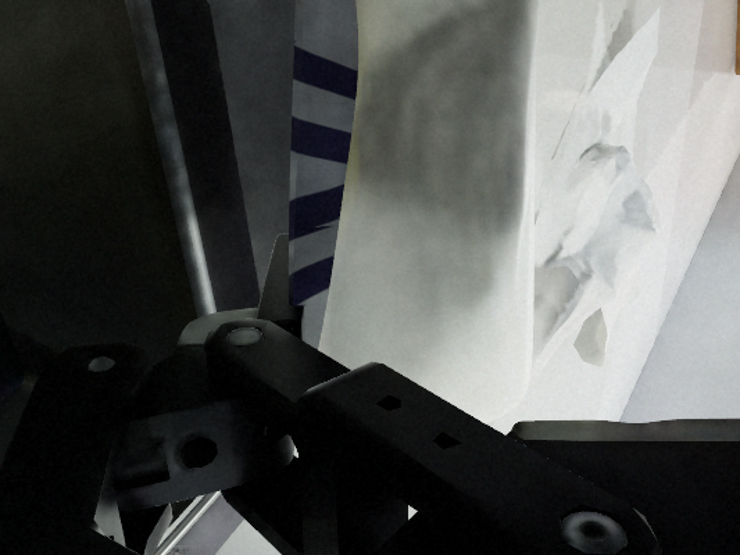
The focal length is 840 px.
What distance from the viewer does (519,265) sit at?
0.533ft

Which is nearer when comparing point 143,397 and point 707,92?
point 143,397

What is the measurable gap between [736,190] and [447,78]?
102.4cm

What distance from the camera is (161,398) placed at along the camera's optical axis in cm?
11.2

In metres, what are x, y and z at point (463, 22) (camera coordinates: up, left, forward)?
(0.046, -0.017, 0.152)

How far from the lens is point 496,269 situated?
0.15 meters

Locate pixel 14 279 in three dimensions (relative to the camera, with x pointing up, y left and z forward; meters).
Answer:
(-0.001, 0.092, 0.216)

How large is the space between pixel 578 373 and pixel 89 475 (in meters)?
0.49

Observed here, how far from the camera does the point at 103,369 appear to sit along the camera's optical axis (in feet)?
0.36

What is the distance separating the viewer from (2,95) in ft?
0.59

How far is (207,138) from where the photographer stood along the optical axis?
0.554 ft

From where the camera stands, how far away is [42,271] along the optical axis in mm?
207

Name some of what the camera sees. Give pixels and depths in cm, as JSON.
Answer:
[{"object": "crumpled white napkin", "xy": [603, 211], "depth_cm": 41.7}]

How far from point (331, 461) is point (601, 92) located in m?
0.37

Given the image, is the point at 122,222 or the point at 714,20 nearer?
the point at 122,222

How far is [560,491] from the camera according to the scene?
3.12 inches

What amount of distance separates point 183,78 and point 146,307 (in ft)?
0.19

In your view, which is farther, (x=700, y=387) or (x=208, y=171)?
(x=700, y=387)
